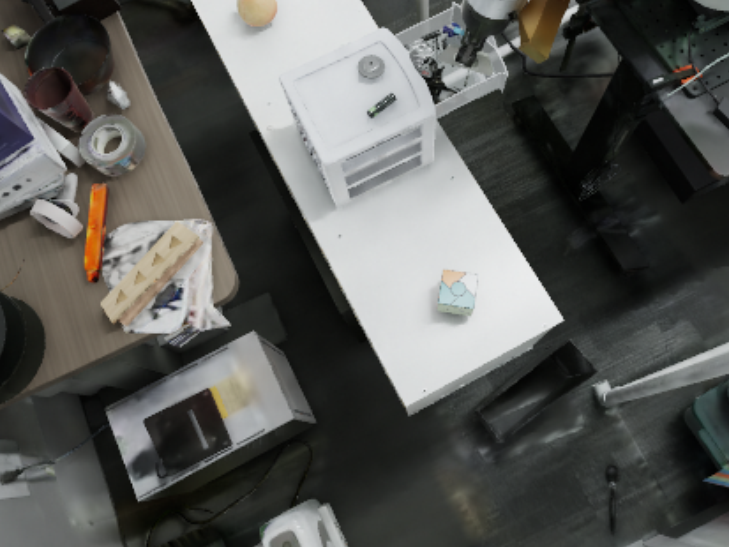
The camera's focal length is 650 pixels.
The dark red cup at (57, 92) — depth? Round it. 1.3 metres
Compute the depth of the spot at pixel (572, 41) in camera coordinates. Round it. 1.3 metres
From the camera, how far is the wooden block board at (142, 284)? Round it. 1.2 metres
How far back from the lens is the spot at pixel (721, 524)? Round it. 1.5 metres
How much is the distance from the white box at (13, 177) to the dark red cup at (57, 92)? Round it. 0.2 metres
